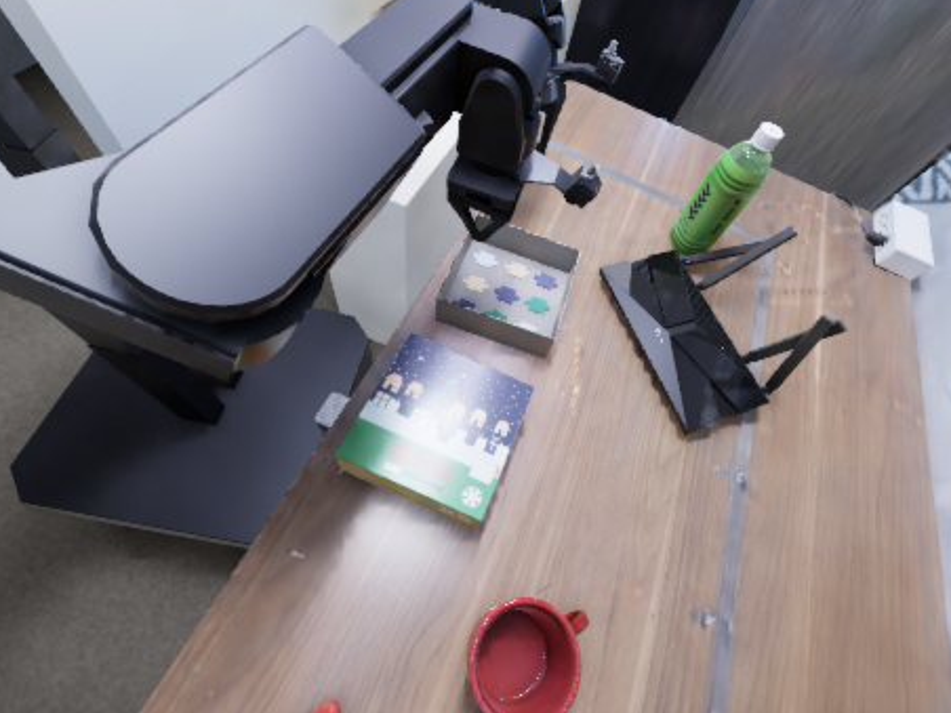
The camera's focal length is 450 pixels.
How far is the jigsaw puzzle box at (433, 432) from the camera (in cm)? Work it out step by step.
Physical size ~ 16.1 cm
Endpoints: (404, 498), (467, 357)
Size in pixels = sqrt((467 - 404)**2 + (498 - 357)**2) = 154 px
Distance from the camera = focal length * physical size / size in pixels = 450 * 16.1 / 154 = 47.0 cm
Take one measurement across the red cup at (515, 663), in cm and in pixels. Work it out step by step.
Physical size ~ 9.3 cm
Endpoints: (467, 657), (580, 673)
Size in pixels = sqrt((580 - 467)**2 + (673 - 657)**2) = 114 px
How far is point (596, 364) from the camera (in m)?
0.604
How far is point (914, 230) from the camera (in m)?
0.811
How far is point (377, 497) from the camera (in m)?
0.476
